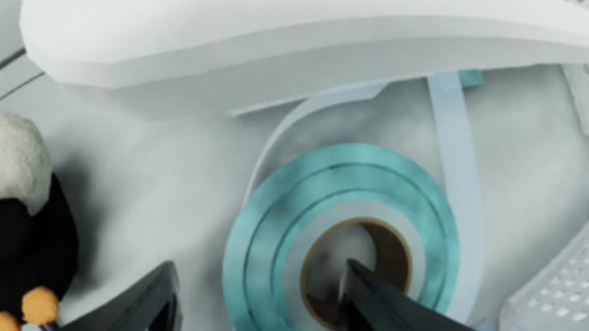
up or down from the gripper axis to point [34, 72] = up
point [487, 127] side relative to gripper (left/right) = right
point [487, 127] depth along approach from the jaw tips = 54mm
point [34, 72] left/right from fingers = left: 137mm
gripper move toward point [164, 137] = left: 42mm, up: 36mm, forward: 49mm
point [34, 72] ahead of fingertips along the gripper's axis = 73mm
